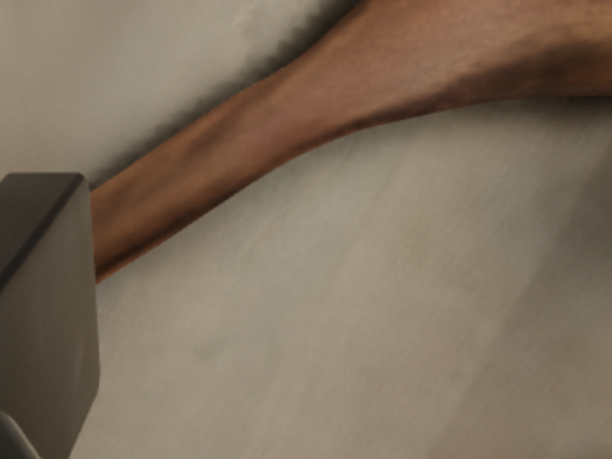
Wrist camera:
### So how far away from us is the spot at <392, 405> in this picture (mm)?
286 mm

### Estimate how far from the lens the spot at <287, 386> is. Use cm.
28.7 cm

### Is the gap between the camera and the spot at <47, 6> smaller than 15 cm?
no

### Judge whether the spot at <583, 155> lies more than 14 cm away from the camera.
yes

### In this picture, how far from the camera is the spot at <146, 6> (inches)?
10.6 in

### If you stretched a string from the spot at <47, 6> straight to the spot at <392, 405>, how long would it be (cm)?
10.1 cm

